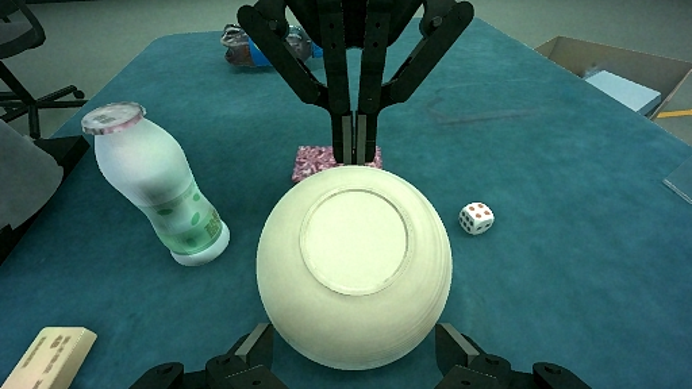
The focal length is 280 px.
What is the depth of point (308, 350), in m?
0.13
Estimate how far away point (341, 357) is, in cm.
12.6
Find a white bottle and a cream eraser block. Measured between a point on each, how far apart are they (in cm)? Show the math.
White bottle: pixel (149, 168), depth ~ 14.4 cm
Cream eraser block: pixel (54, 361), depth ~ 15.1 cm
Gap in the image plane ~ 11.6 cm
Depth gap = 15.1 - 14.4 = 0.7 cm
Total distance = sqrt(gap in the image plane**2 + depth gap**2) = sqrt(11.6**2 + 0.7**2) = 11.6 cm
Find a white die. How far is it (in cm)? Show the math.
Position in the image: (480, 220)
Edge pixels: (464, 229), (487, 206)
Apparent size = sqrt((487 - 464)**2 + (229 - 206)**2) = 33 px
Physical size ~ 2.4 cm
Distance from the camera = focal length * physical size / apparent size = 280 * 2.4 / 33 = 20.4 cm
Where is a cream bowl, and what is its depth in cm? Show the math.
Position in the image: (362, 235)
Edge pixels: (354, 166), (354, 369)
Apparent size = 369 - 166 = 203 px
Physical size ~ 9.7 cm
Distance from the camera = focal length * physical size / apparent size = 280 * 9.7 / 203 = 13.4 cm
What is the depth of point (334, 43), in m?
0.15
